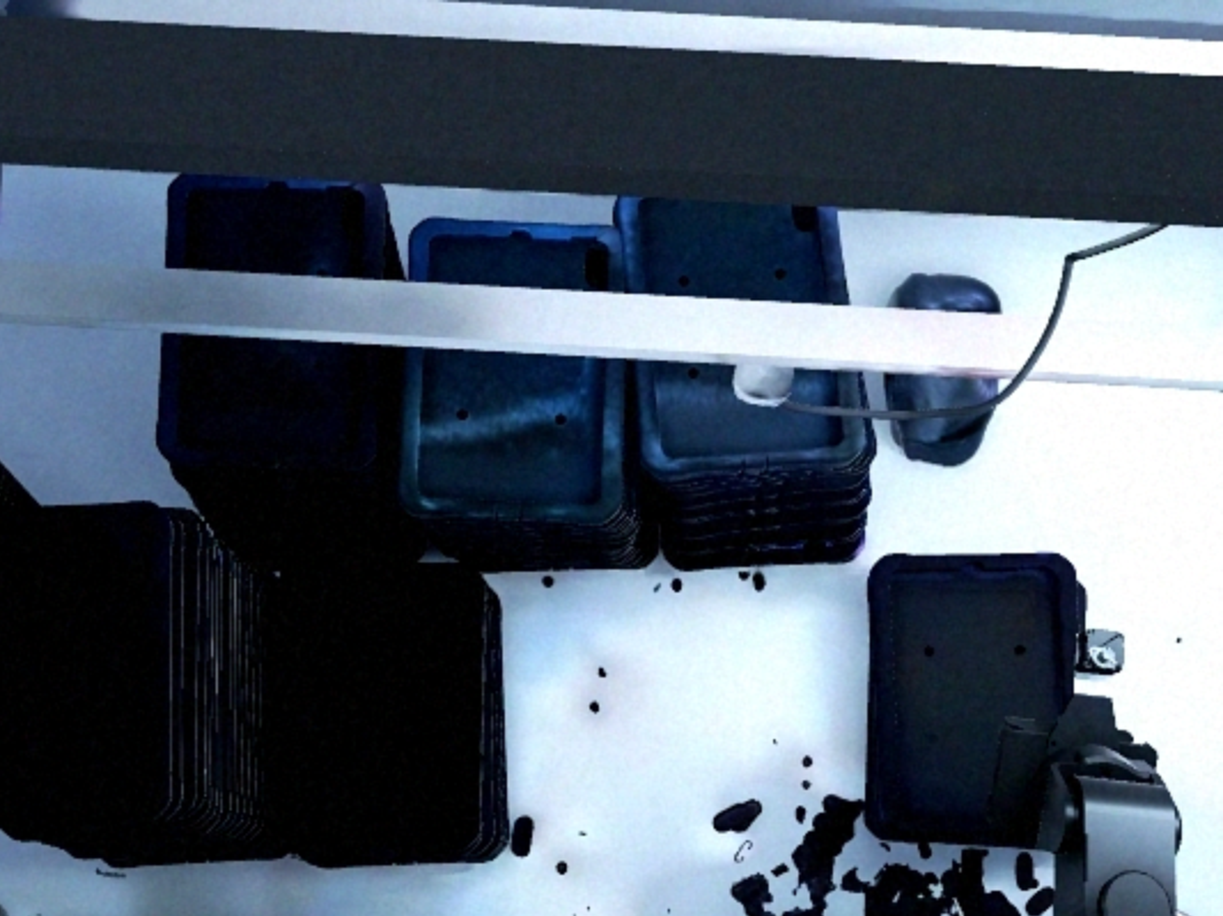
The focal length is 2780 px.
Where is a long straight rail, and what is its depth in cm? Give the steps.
Pixel: (957, 336)
Edges: (398, 346), (401, 282)
Apparent size = √((401 − 398)² + (346 − 282)²) = 64 px
Actual size ≈ 3.9 cm
Depth = focal length × actual size / apparent size = 2780 × 3.9 / 64 = 169.4 cm
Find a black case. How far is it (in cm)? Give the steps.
Pixel: (379, 703)
Edges: (373, 848), (379, 562)
Apparent size = √((379 − 373)² + (848 − 562)²) = 286 px
Actual size ≈ 20.3 cm
Depth = focal length × actual size / apparent size = 2780 × 20.3 / 286 = 197.3 cm
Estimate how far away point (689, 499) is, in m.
1.895
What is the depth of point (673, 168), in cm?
126.0
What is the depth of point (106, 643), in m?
1.750
